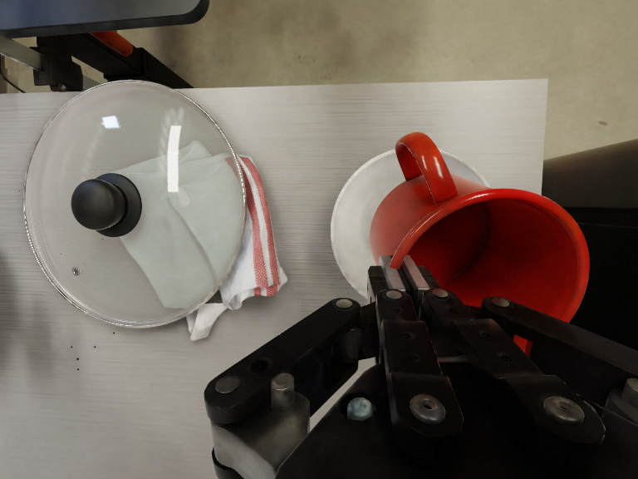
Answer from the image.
I'd like to know which is nearer the camera: the glass lid near (118, 246) or the surface at (493, 61).

the glass lid near (118, 246)

whats closer to the camera the surface at (116, 347) or the surface at (627, 445)

the surface at (627, 445)

How far off is the surface at (515, 292) from whoever took this picture?

7.5 inches

When you look at this picture and think about how far things are from the camera, which would you say is nearer, the surface at (261, 99) or the surface at (250, 73)?

the surface at (261, 99)

How far off is the surface at (569, 208) from whoever took this picture?

16.1 inches

